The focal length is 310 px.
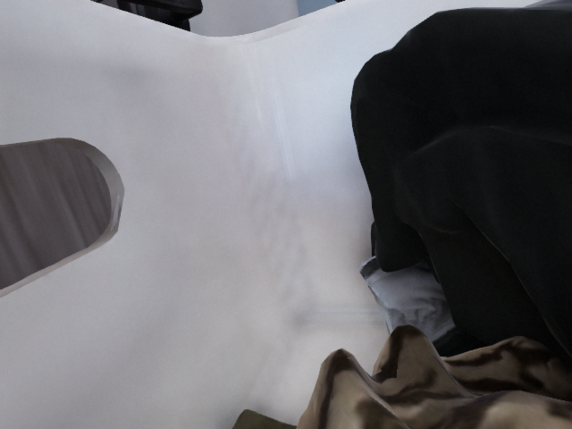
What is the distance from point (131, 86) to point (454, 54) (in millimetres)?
89

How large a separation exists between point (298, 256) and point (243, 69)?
0.334ft

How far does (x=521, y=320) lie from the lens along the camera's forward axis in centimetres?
7.6

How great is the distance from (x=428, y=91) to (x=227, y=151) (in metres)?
0.09

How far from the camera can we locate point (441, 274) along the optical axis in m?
0.10

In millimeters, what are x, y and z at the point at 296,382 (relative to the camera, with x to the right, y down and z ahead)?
(5, 78, 146)

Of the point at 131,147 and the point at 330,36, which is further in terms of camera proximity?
the point at 330,36

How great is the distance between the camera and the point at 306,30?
0.474 feet

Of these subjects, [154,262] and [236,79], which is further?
[236,79]

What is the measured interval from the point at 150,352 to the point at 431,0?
0.536ft

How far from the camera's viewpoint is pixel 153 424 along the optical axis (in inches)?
3.49

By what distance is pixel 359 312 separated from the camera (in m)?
0.18

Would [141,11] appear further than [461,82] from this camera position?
Yes

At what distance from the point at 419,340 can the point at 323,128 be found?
0.11 meters

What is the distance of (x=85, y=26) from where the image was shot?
0.280 ft

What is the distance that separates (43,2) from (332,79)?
107mm

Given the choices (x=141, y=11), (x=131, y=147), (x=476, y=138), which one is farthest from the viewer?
(x=141, y=11)

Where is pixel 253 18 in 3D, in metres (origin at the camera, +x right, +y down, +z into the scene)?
(-0.104, -0.623, 0.997)

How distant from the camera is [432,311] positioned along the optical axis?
113 mm

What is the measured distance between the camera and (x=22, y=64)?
70 millimetres

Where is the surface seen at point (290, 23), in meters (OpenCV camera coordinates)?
(0.002, -0.089, 0.146)

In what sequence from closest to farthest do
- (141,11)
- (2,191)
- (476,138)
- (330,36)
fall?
1. (476,138)
2. (330,36)
3. (2,191)
4. (141,11)

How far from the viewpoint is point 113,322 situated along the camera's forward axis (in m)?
0.08
